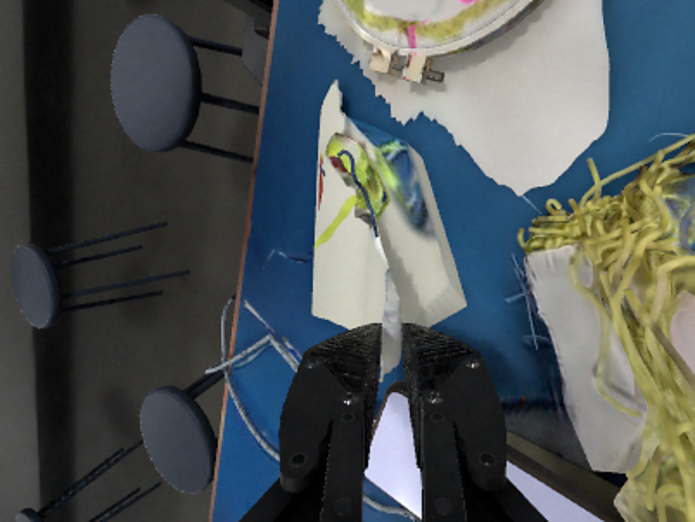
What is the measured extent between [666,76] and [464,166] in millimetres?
99

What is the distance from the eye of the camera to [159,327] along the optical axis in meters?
1.831

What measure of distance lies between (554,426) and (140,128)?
37.91 inches

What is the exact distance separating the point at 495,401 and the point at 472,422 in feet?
0.040

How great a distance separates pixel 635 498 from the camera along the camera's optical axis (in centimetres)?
13.5

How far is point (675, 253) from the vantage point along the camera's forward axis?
10.5cm

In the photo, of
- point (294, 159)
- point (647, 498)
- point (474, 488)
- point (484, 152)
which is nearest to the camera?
point (474, 488)

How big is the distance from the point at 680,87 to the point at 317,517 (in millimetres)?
210

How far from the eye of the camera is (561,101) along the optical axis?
14.5cm

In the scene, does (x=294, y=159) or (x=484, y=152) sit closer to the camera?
(x=484, y=152)

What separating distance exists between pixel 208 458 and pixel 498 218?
102.0cm

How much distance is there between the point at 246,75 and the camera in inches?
46.91

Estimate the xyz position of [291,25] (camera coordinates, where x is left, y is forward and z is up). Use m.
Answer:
(0.036, 0.220, 0.168)

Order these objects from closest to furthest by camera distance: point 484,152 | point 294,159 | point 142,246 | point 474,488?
point 474,488 < point 484,152 < point 294,159 < point 142,246

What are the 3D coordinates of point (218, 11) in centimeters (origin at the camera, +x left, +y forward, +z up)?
(45.7, 119.3, 93.9)

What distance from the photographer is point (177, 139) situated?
0.771 metres

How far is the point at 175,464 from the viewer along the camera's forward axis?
1050 mm

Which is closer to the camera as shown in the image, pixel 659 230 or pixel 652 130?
pixel 659 230

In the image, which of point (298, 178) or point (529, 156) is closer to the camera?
point (529, 156)

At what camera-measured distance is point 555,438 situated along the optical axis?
0.626ft

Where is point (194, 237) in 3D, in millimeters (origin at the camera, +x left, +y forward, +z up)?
(634, 1543, 132)

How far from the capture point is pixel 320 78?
0.218 m

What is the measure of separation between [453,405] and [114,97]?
105.3 centimetres
